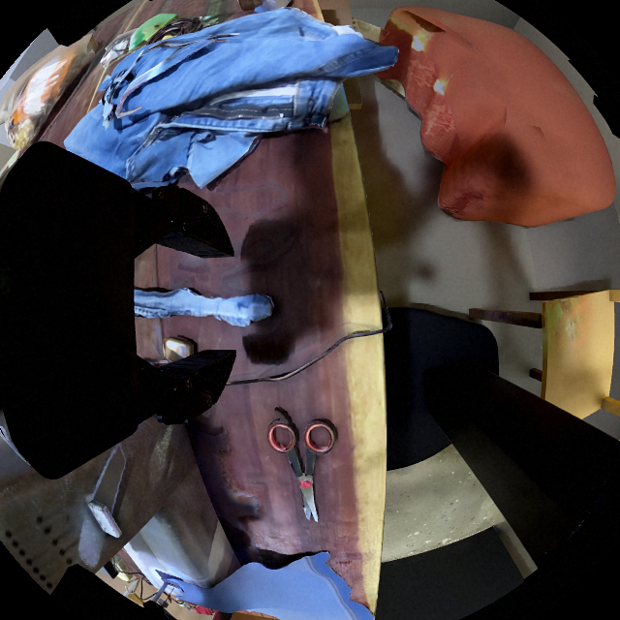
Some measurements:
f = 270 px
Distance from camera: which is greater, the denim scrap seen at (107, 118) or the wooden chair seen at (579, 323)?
wooden chair

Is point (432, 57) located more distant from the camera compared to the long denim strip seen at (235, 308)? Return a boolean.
True

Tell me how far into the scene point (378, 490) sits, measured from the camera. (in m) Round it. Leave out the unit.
0.23

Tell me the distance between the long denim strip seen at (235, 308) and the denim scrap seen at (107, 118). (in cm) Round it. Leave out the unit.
28

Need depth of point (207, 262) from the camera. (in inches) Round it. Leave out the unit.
9

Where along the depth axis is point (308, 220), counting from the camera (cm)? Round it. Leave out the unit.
23

